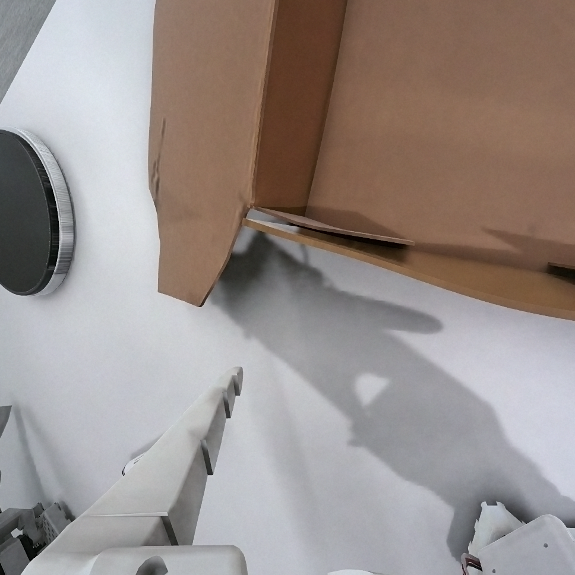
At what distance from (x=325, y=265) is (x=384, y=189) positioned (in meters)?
0.055

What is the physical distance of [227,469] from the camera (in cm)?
22.1

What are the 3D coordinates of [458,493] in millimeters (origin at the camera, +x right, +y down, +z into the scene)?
(103, 124, 149)

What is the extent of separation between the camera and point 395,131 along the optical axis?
5.25 inches

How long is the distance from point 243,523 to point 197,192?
279mm

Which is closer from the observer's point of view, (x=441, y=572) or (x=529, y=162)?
(x=529, y=162)

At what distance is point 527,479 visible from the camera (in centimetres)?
13.4

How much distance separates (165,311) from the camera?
0.223 metres

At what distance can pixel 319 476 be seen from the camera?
0.607 ft

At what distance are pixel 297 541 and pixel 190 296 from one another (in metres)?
0.220

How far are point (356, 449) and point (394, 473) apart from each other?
26mm

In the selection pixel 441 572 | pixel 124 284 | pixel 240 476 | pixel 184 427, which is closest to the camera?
pixel 184 427

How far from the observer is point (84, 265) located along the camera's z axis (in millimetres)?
259

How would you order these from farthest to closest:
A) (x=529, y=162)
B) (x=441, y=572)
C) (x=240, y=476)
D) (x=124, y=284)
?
1. (x=124, y=284)
2. (x=240, y=476)
3. (x=441, y=572)
4. (x=529, y=162)

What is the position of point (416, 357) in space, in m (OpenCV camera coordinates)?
(0.076, 0.042, 0.148)

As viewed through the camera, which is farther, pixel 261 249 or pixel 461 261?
pixel 261 249

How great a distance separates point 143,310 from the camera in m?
0.234

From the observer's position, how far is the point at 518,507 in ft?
0.452

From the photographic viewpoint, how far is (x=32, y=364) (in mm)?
334

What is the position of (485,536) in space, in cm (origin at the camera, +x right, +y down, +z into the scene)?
(10.4, 13.1, 13.0)

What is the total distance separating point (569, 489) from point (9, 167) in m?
0.502

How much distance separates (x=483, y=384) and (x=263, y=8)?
0.200m

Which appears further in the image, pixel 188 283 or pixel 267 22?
pixel 188 283
